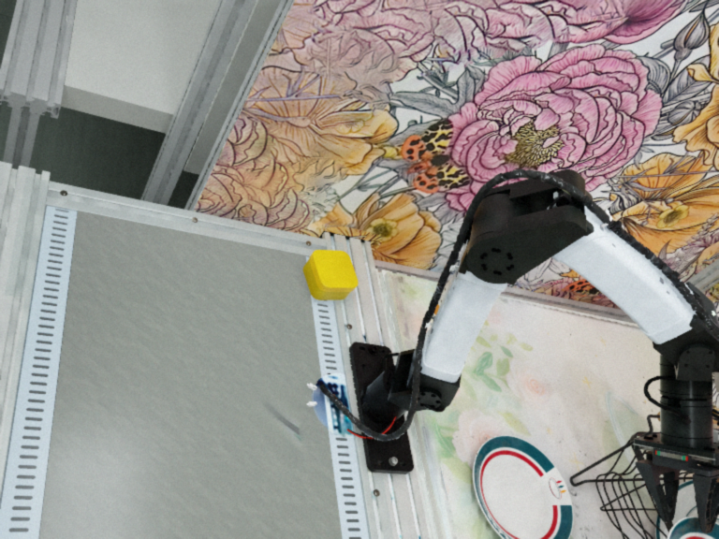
Estimate the true distance between the white plate located at [517, 474] and the black wire dish rack located at [645, 433]. Report lengths in inches. 7.7 inches.
Between pixel [250, 58] and pixel [671, 485], how far is it (inches)? 32.2 inches.
Need depth of pixel [138, 72] from the camera. Report lengths in inches. 46.7 inches.
From the camera, how far is the yellow box located at [315, 288] (inches)? 41.8 inches.
Based on this photo, what's the distance between pixel [588, 153] and the yellow box located at [315, 288] (inches)? 19.1 inches.
Which one is deeper in the image, the white plate located at [517, 474] or pixel [671, 485]? The white plate located at [517, 474].
